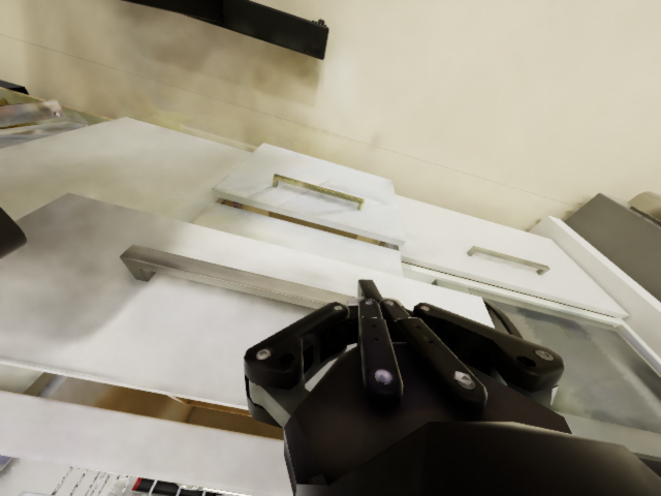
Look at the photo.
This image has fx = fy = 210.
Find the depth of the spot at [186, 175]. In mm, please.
Estimated at 551 mm.
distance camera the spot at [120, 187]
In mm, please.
Roughly 462 mm from the viewpoint.
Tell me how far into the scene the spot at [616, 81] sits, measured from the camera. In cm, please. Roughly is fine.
Around 60 cm.
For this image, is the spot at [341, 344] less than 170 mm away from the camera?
Yep.
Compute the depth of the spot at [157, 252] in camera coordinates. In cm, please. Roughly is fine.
16 cm.
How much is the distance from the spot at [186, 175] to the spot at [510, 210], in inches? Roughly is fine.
Best guess: 46 in.
